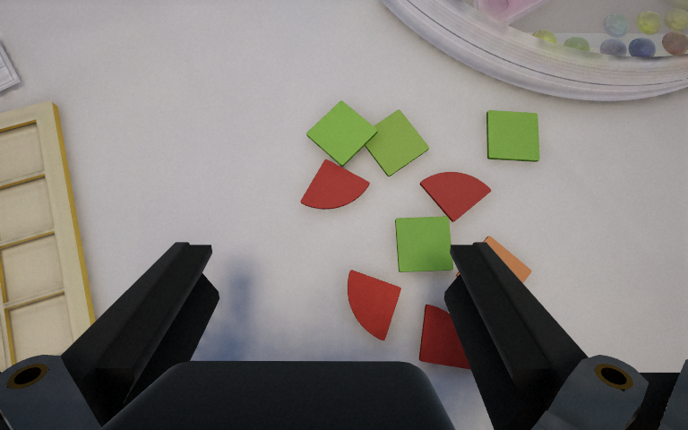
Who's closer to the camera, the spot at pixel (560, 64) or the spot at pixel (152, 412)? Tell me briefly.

The spot at pixel (152, 412) is closer.

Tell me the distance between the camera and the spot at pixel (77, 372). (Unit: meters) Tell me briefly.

0.079 m or so.

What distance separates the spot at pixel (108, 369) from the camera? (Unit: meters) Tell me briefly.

It's 0.081 m away.

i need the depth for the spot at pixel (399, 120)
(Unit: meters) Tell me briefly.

I'd estimate 0.205 m.

